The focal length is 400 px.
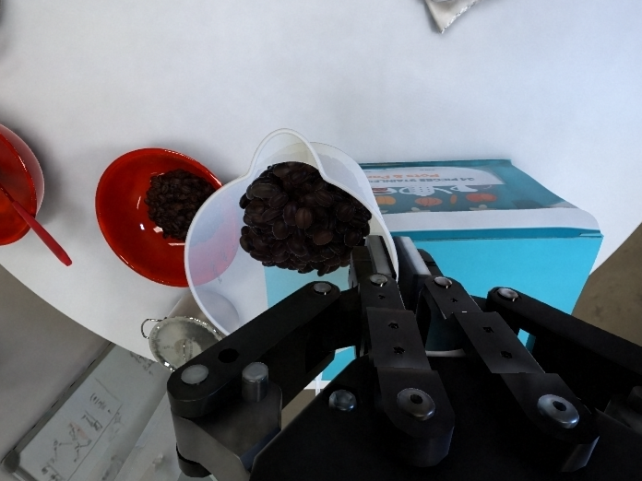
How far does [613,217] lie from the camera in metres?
0.435

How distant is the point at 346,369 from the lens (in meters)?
0.092

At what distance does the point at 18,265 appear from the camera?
545 millimetres

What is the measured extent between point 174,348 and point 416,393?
47.1 centimetres

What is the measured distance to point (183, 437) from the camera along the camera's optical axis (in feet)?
0.277

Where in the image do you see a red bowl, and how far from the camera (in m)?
(131, 184), 0.448 m

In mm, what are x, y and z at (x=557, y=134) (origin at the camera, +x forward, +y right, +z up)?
(404, 236, 105)

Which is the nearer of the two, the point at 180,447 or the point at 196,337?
the point at 180,447

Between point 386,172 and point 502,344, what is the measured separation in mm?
325

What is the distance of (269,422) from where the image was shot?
8.3 centimetres

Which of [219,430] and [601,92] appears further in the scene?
[601,92]

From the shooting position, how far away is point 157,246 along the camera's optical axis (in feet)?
1.582

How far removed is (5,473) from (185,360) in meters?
0.926

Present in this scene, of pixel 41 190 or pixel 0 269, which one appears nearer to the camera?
pixel 41 190

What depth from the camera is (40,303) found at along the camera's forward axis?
1250 millimetres

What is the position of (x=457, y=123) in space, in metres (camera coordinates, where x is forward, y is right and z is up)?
(0.409, 0.138, 0.118)

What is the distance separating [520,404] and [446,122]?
0.379 metres

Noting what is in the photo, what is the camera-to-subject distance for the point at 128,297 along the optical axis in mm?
549
